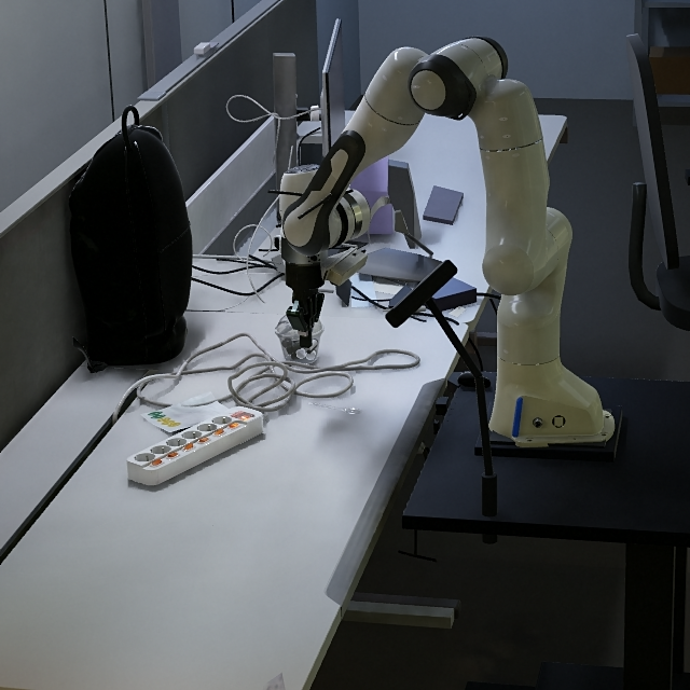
- the black backpack at [125, 260] compared to the notebook at [440, 209], nearer: The black backpack.
- estimated depth of the white power strip at [235, 423]: 384 cm.
- the coiled power cable at [240, 402] depth (from camera): 397 cm.
- the spot at pixel [478, 385] distance from lens: 335 cm.
- excess range of the spot at pixel [208, 326] relative to the spot at pixel [492, 401]: 58 cm.
- nearer the camera, the spot at pixel [127, 325] or the spot at pixel [523, 183]: The spot at pixel [523, 183].
- the notebook at [440, 209] to the coiled power cable at [240, 402] straight line: 134 cm.
- the spot at pixel [524, 374] depth value: 360 cm.
